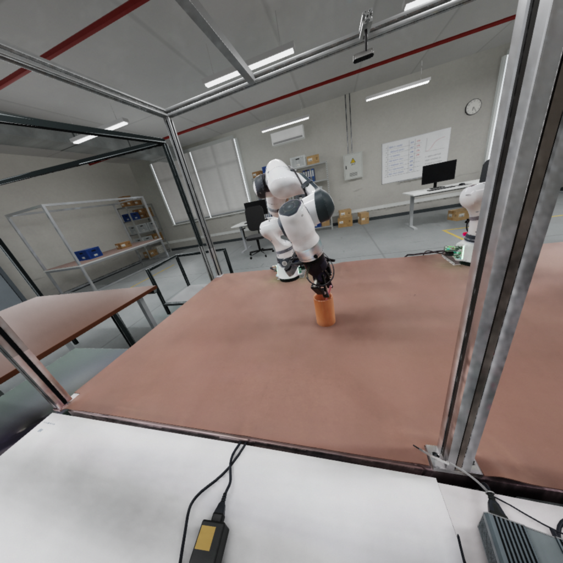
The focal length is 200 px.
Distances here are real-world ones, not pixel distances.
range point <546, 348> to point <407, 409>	47 centimetres
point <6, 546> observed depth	43 centimetres
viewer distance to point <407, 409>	51 centimetres
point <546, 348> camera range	59 centimetres
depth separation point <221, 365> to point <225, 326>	25 centimetres
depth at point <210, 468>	49 centimetres
